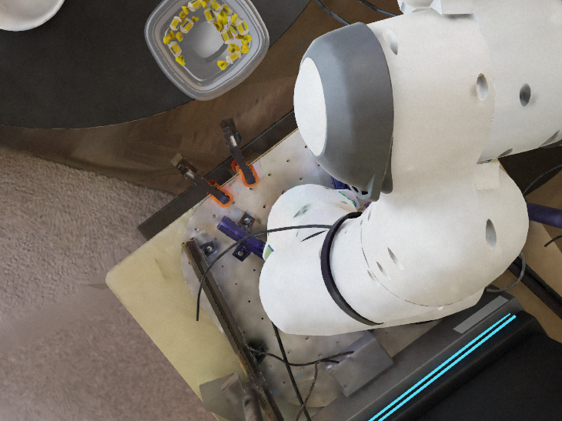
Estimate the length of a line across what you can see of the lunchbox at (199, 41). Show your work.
Physical span ~ 17.7 cm
Edges: (161, 70), (251, 3)
Apparent span = sqrt((251 - 161)**2 + (70 - 3)**2) = 112 px
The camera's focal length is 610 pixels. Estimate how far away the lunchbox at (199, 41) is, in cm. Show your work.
Depth = focal length * physical span / apparent span = 610 * 17.7 / 112 = 96.4 cm
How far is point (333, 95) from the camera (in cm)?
38.2
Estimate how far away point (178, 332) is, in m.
1.09
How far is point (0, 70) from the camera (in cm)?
100.5
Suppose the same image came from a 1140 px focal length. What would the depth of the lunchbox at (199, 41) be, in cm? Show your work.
Depth = focal length * physical span / apparent span = 1140 * 17.7 / 112 = 180.2 cm
